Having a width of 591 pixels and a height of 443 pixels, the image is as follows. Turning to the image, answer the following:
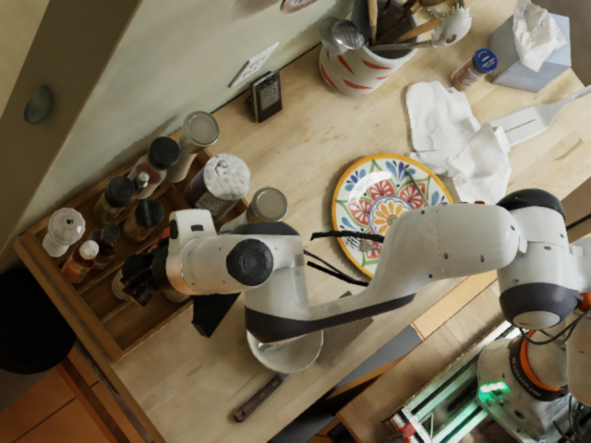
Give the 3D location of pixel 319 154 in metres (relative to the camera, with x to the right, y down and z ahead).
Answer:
(0.045, -0.128, 2.442)

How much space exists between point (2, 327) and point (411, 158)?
85.1 centimetres

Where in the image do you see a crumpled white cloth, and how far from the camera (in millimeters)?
[451,138], 2524 millimeters

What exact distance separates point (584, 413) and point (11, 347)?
1.113 meters

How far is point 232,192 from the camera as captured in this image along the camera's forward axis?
2.186m

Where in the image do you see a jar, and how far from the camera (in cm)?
(102, 212), 218.7 cm

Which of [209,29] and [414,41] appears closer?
[209,29]

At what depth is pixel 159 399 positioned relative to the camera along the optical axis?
2.182 m

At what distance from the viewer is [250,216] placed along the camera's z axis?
2.167 metres

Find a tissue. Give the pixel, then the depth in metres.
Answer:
(537, 46), 2.519 metres

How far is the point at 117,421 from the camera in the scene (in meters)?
3.086

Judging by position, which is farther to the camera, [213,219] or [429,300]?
[429,300]

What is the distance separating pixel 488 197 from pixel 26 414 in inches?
48.52

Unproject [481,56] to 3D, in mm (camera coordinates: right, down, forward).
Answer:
(366, -324, 2516)

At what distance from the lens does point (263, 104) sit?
2386 mm

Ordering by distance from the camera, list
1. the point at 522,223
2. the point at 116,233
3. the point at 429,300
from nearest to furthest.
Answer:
the point at 522,223, the point at 116,233, the point at 429,300

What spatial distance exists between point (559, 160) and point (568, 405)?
1.741 feet

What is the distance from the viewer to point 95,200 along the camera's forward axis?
2.240 metres

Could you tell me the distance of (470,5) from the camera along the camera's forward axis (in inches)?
105.66

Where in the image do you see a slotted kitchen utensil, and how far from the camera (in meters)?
(523,115), 2.641 meters

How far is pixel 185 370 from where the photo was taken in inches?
87.17
